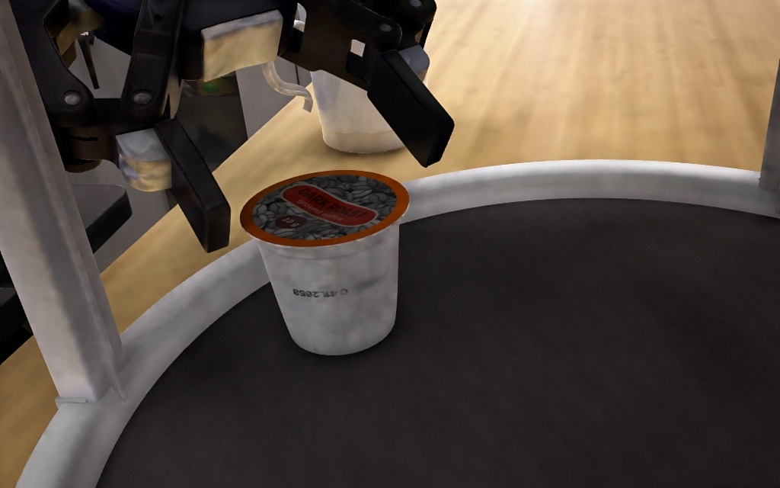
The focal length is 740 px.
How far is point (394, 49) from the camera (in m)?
0.26
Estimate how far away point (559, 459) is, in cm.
18.5
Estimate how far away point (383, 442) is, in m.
0.20
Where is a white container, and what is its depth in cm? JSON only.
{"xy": [302, 245], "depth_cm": 20.1}
